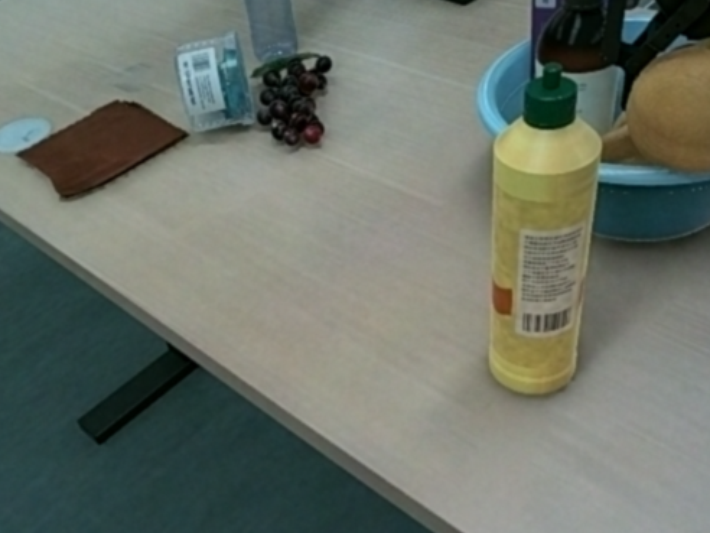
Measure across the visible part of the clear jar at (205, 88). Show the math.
Physical size: about 9.2 cm
Edges: (196, 42), (214, 128)
Apparent size = sqrt((214 - 196)^2 + (128 - 42)^2) = 88 px
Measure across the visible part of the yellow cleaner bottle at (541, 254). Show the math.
Physical size: about 5.7 cm
Edges: (492, 253), (587, 255)
Apparent size = sqrt((587 - 492)^2 + (255 - 253)^2) = 95 px
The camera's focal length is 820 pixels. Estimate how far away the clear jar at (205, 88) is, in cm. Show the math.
Depth = focal length * physical size / apparent size = 820 * 9.2 / 88 = 85.7 cm
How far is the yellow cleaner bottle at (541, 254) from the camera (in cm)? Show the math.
Depth = focal length * physical size / apparent size = 820 * 5.7 / 95 = 49.2 cm
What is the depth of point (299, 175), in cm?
84.2
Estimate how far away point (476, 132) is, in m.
0.844
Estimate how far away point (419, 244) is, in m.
0.730
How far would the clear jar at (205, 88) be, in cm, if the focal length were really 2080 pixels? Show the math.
Depth = focal length * physical size / apparent size = 2080 * 9.2 / 88 = 217.5 cm
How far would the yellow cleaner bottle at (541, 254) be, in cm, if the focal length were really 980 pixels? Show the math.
Depth = focal length * physical size / apparent size = 980 * 5.7 / 95 = 58.8 cm
